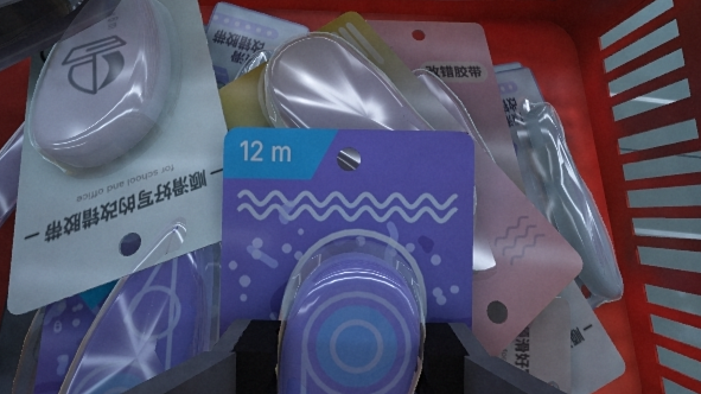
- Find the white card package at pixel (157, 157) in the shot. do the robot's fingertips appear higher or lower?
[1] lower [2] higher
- 1
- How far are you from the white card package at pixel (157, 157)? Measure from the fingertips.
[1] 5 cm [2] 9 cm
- 2
